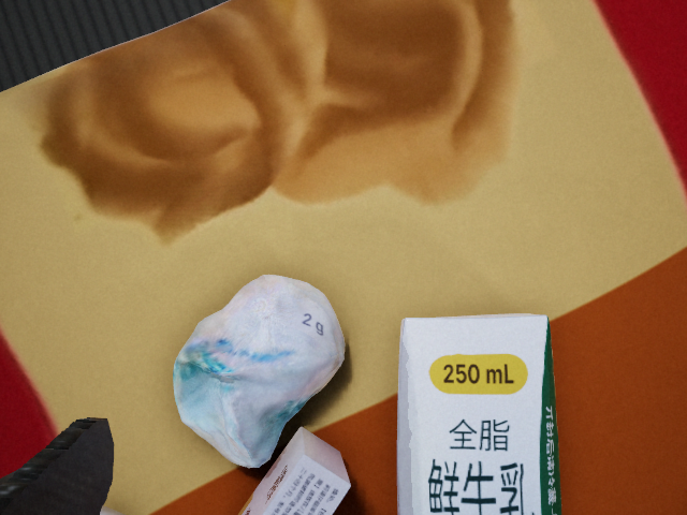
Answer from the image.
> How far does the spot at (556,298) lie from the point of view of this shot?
28.2 cm.
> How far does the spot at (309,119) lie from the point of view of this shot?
29.8 cm.
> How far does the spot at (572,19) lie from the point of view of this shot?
29.9 cm.
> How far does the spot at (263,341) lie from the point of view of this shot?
25.7 cm.
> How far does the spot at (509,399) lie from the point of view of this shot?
23.9 cm.
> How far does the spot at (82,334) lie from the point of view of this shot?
28.9 cm.
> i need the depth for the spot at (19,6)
87.5 cm.
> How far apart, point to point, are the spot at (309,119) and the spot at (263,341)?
9.7 cm.
